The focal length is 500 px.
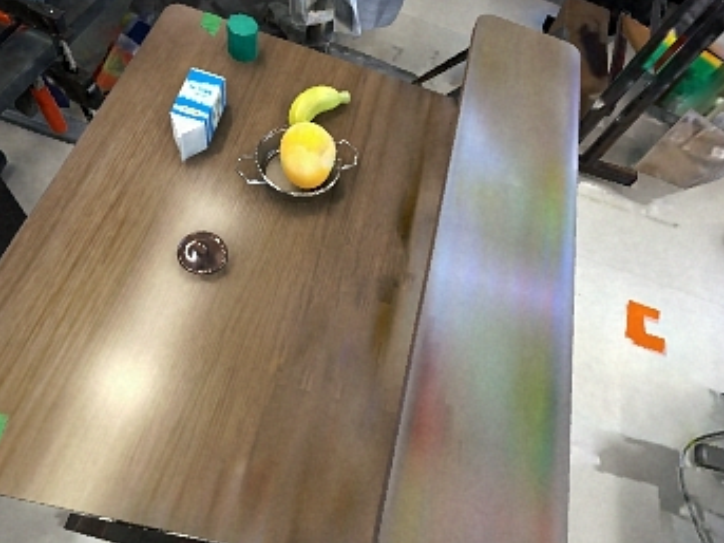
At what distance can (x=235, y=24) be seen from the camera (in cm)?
67.2

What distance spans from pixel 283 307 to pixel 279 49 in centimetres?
39.3

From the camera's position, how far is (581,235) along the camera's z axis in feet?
5.272

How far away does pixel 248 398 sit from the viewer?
18.83 inches

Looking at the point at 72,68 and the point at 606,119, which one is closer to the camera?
the point at 72,68

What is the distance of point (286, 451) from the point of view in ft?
1.509

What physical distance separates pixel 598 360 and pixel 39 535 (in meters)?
1.392

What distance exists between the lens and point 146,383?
469 millimetres

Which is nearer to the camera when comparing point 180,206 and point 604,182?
point 180,206

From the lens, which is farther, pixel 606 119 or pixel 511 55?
pixel 606 119

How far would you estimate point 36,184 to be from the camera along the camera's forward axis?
52.40 inches

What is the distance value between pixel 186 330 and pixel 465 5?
203.4 centimetres

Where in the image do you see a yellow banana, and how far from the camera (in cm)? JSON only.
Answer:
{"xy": [315, 98], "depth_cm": 65.2}

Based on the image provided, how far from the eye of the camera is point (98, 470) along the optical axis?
0.425 metres

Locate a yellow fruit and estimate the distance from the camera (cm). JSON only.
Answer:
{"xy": [313, 140], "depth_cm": 57.0}

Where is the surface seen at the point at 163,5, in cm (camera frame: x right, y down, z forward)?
(-63.8, -85.3, 174.5)

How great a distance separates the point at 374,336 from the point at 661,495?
1.144 metres

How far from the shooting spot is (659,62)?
179.6 centimetres

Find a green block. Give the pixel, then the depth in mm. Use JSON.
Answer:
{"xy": [241, 49], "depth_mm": 682}

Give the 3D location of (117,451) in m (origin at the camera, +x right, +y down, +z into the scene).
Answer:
(-0.213, 0.158, 0.435)
